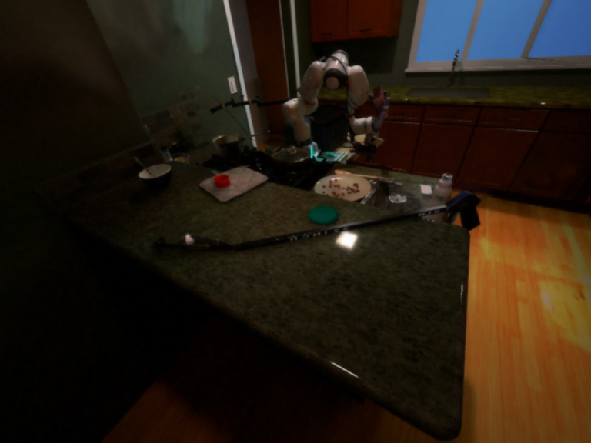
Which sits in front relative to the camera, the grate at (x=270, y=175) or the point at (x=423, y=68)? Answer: the grate at (x=270, y=175)
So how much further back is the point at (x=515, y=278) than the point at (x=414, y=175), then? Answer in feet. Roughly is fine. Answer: 2 feet
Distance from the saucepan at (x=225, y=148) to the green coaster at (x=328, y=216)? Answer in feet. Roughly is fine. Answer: 3 feet
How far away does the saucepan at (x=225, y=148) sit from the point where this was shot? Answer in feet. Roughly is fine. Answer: 5 feet
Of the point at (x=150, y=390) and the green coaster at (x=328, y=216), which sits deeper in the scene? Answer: the point at (x=150, y=390)
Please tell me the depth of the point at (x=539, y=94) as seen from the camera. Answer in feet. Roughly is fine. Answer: 7 feet
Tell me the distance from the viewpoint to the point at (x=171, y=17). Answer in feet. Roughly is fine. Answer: 5 feet
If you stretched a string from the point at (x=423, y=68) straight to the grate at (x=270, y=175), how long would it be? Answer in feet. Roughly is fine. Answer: 8 feet
